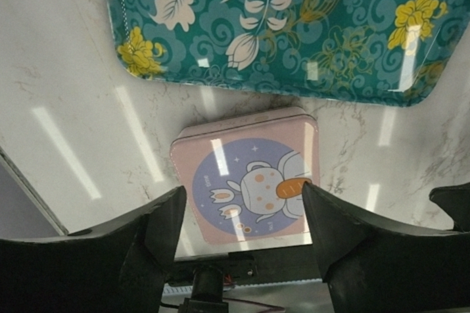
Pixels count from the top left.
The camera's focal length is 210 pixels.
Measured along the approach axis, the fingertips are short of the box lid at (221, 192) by 69 mm.
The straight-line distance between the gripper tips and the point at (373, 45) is 241 mm.
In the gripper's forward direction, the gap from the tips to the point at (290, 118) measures 114 mm.
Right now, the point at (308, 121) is 133 mm from the gripper tips.
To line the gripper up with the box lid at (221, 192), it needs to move 27 mm left.
